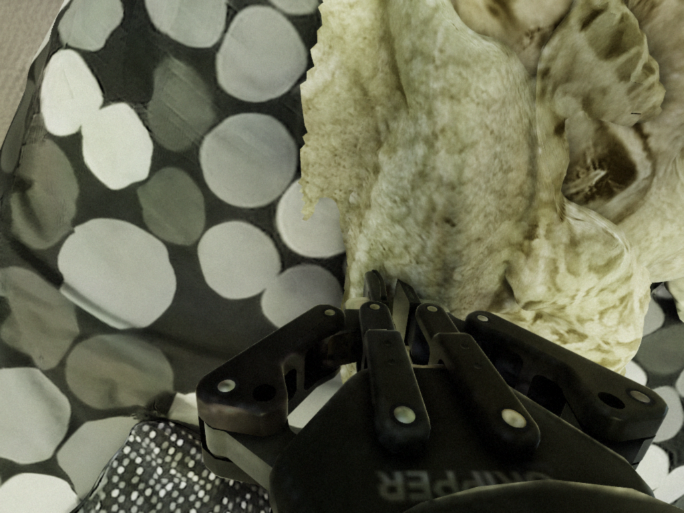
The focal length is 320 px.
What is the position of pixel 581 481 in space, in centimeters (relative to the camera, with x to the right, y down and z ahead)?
(5.0, 4.7, 6.6)

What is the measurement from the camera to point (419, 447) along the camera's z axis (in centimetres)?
6.8

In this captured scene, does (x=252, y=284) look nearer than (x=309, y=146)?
No

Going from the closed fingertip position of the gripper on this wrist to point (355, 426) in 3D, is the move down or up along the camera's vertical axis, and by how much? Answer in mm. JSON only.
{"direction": "down", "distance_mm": 23}

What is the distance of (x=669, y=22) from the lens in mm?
119

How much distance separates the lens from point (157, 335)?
0.764ft

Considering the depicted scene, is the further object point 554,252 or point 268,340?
point 554,252

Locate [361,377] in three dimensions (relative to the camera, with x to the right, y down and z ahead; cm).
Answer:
(0.6, 3.5, 9.2)

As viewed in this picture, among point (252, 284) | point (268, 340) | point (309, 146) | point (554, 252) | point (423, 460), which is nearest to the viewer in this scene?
point (423, 460)

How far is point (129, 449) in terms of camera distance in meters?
0.238

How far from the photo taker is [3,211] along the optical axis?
0.799 ft

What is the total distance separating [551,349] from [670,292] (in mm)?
221

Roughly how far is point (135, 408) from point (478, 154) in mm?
317

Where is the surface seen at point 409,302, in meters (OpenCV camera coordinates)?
(0.029, 0.020, 0.136)

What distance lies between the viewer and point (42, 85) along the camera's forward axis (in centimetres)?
21.9

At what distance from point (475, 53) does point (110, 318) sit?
0.880 feet

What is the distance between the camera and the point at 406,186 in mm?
131

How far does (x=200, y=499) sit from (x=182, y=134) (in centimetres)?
26.0

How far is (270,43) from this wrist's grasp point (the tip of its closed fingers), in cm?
15.2

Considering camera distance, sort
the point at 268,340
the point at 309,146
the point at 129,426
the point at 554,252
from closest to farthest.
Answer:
the point at 268,340 → the point at 554,252 → the point at 309,146 → the point at 129,426

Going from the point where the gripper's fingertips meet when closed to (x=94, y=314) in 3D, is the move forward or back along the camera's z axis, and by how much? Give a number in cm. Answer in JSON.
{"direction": "forward", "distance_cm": 5.3}

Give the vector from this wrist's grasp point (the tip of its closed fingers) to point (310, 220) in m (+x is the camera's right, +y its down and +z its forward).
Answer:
(-0.042, -0.040, 0.023)

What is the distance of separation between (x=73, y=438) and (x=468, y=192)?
1.162 feet

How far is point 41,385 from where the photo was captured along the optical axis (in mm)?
250

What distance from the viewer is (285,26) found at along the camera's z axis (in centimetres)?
17.6

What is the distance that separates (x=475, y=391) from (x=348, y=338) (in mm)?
50

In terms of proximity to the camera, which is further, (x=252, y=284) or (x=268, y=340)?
(x=252, y=284)
